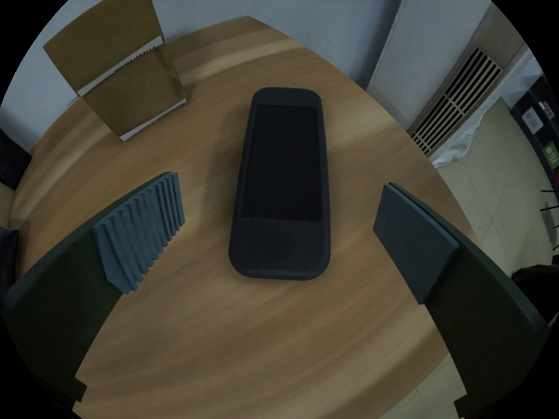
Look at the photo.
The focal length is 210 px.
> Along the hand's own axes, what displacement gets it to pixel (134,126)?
6.1 inches left, 1.6 inches up, 4.3 inches forward
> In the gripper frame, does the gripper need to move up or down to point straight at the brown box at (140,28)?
Up
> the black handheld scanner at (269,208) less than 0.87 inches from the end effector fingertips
No
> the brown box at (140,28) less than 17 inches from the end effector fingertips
Yes
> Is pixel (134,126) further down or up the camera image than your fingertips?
Up
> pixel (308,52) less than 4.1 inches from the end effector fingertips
No
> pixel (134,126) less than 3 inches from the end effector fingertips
No
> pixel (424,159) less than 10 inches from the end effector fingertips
Yes
